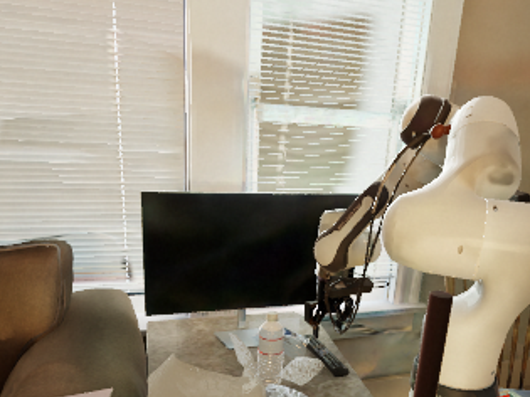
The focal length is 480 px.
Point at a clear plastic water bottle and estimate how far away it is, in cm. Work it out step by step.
Position in the image: (275, 349)
Endpoints: (270, 321), (270, 388)
Apparent size = 388 - 321 = 67 px
Actual size ≈ 17.4 cm
Distance = focal length × actual size / apparent size = 480 × 17.4 / 67 = 124.7 cm
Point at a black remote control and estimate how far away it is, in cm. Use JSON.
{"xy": [328, 364], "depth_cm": 129.3}
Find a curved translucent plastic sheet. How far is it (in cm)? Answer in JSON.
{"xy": [227, 396], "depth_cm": 102.2}
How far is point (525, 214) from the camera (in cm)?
58.3
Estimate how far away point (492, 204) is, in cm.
60.0
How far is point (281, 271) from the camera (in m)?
1.399
